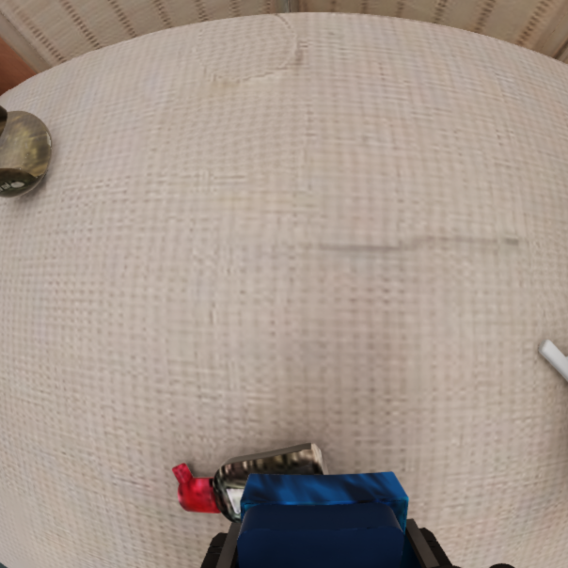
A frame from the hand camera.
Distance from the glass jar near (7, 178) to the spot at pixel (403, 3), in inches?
23.8 in
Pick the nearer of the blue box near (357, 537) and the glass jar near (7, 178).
the blue box
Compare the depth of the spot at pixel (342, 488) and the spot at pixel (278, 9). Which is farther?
the spot at pixel (278, 9)
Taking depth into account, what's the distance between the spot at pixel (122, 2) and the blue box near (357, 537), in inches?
27.8 in
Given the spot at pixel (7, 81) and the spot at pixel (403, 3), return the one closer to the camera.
the spot at pixel (403, 3)
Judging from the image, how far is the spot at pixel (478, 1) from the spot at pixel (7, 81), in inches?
36.3 in
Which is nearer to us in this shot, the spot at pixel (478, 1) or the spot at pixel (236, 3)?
the spot at pixel (478, 1)
